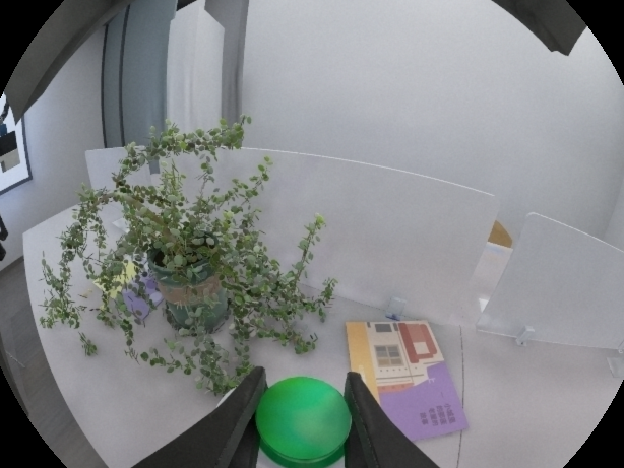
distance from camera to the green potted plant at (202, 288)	372 mm
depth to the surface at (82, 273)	489 mm
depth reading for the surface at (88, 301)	409 mm
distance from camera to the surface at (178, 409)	262 mm
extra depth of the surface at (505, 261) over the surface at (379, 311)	190 mm
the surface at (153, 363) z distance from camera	272 mm
